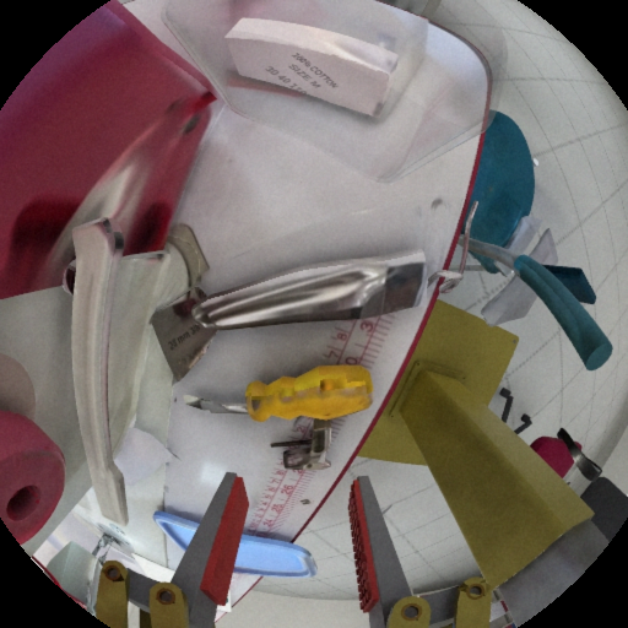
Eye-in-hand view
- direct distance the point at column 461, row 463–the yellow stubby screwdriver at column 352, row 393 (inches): 15.7
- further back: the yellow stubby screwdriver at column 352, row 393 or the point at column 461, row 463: point at column 461, row 463
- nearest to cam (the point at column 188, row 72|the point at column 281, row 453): point at column 188, row 72
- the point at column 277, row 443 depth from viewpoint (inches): 5.3
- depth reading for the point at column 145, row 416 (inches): 5.3
